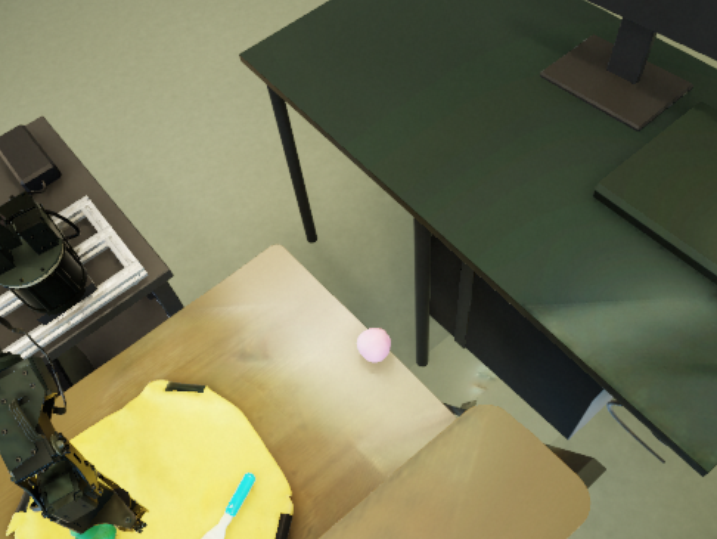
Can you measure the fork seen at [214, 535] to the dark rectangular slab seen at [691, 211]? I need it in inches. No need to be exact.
31 inches
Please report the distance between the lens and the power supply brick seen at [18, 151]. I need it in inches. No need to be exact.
39 inches
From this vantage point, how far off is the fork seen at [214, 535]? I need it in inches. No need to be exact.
26 inches
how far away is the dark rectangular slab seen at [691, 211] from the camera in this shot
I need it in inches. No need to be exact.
36 inches
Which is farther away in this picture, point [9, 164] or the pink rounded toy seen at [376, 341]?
point [9, 164]
